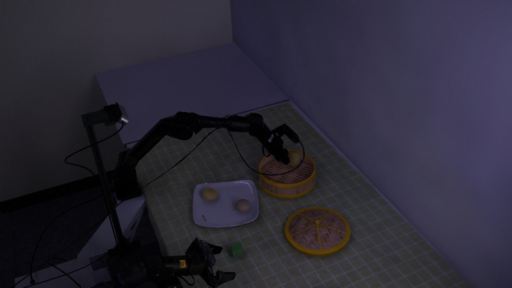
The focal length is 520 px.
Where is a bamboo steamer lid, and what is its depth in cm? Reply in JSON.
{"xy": [310, 234], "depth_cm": 173.8}
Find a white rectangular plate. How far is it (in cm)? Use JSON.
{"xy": [222, 214], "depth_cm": 187.2}
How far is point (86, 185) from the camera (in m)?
3.173
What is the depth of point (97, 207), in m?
3.058
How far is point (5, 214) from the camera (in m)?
3.041
